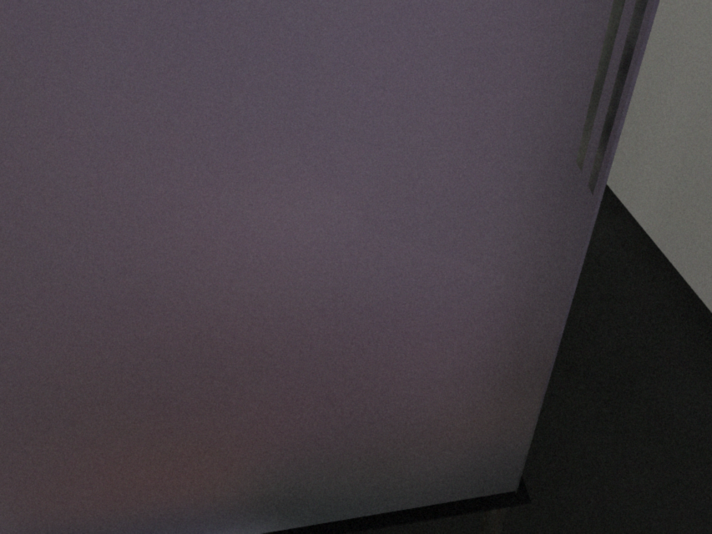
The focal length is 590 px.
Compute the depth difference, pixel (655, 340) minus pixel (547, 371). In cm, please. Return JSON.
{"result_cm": 129}
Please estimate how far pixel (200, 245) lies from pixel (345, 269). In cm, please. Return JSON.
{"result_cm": 14}
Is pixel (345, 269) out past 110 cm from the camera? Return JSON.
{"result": false}
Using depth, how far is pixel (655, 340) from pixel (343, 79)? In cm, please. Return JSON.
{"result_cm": 194}
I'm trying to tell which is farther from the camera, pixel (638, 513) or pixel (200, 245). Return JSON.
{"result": "pixel (638, 513)"}
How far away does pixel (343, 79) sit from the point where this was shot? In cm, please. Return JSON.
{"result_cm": 46}
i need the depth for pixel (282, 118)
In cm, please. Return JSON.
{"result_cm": 47}
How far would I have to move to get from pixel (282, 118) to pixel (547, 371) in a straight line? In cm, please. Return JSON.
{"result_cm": 49}
